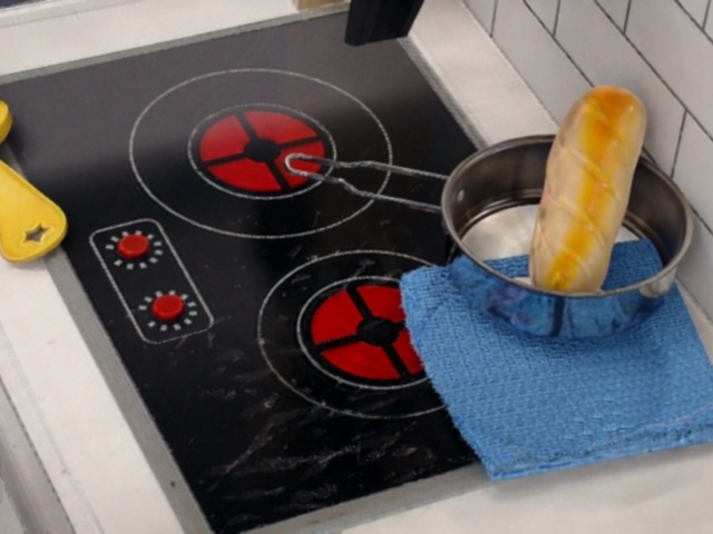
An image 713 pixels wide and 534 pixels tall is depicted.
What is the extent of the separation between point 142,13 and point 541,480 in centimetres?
31.2

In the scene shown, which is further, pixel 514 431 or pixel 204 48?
pixel 204 48

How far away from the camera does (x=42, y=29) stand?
41.60 inches

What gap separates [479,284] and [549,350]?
0.04m

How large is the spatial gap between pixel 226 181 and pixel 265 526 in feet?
0.61

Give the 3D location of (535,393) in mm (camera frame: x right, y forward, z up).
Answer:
(67, 904, -47)

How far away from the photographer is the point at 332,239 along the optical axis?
37.95 inches

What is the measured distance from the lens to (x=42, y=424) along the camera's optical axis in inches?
34.82

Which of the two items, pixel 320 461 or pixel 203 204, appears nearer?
pixel 320 461

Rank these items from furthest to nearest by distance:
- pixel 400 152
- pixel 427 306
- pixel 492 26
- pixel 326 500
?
pixel 492 26 → pixel 400 152 → pixel 427 306 → pixel 326 500

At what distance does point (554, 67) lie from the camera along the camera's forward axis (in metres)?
1.03

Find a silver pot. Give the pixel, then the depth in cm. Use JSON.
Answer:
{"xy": [515, 176], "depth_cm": 97.6}

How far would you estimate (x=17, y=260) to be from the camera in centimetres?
94.1

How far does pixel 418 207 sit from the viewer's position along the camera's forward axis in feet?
3.07

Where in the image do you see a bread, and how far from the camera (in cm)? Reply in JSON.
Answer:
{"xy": [582, 154], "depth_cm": 93.6}

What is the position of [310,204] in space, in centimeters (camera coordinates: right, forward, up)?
(-1.9, 97.9, 2.5)

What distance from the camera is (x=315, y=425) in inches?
34.98

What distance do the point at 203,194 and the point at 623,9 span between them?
183mm

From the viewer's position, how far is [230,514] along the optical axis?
0.85 metres
